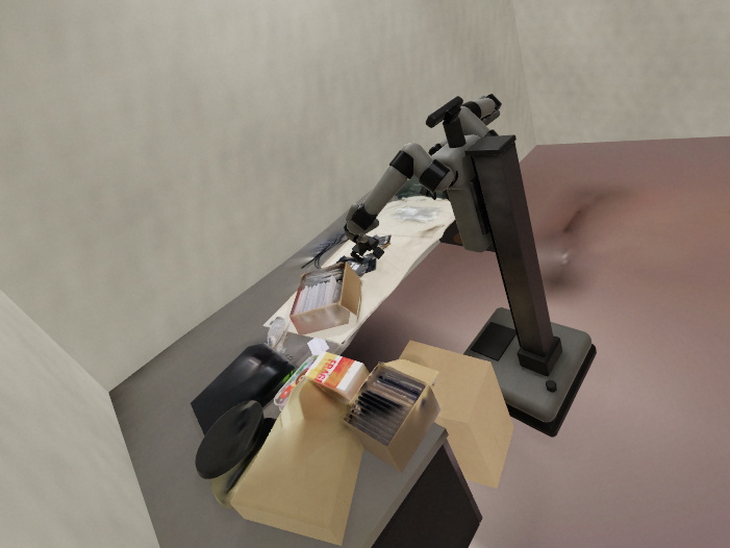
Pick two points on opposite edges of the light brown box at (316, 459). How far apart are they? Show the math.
Real span ≈ 26.7 cm
Edge pixels: (263, 445), (358, 471)
Span in the image = √((358 − 263)² + (471 − 445)²) = 98 px
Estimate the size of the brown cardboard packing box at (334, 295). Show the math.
Real span ≈ 28.5 cm
Edge pixels: (292, 306), (360, 289)
Span in the image = √((360 − 292)² + (306 − 289)²) = 70 px
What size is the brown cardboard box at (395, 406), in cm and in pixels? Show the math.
Real span ≈ 21.0 cm
Edge pixels: (361, 384), (429, 428)
Span in the image = √((429 − 361)² + (428 − 384)²) = 81 px
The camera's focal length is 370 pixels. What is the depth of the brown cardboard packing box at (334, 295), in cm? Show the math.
Distance = focal length × real span / span in the image = 370 × 28.5 / 70 = 150.6 cm
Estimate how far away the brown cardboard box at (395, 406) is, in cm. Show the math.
Distance = focal length × real span / span in the image = 370 × 21.0 / 81 = 95.9 cm
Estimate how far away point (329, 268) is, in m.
1.671
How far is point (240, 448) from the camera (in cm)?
107.0
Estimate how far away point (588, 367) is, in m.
1.672
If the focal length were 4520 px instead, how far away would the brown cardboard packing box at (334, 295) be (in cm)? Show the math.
Distance = focal length × real span / span in the image = 4520 × 28.5 / 70 = 1840.3 cm
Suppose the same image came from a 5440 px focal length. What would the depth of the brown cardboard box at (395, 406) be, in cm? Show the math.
Distance = focal length × real span / span in the image = 5440 × 21.0 / 81 = 1410.4 cm
